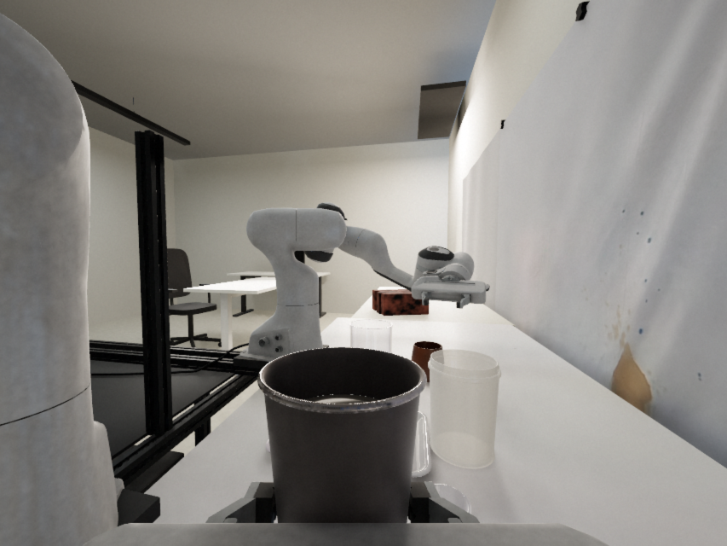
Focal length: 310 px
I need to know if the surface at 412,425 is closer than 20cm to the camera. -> Yes
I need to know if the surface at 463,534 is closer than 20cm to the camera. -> Yes
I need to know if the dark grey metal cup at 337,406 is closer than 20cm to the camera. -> Yes
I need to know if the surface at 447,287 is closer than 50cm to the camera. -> No
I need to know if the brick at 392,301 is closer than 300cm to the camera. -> Yes
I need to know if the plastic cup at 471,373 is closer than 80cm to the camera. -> Yes
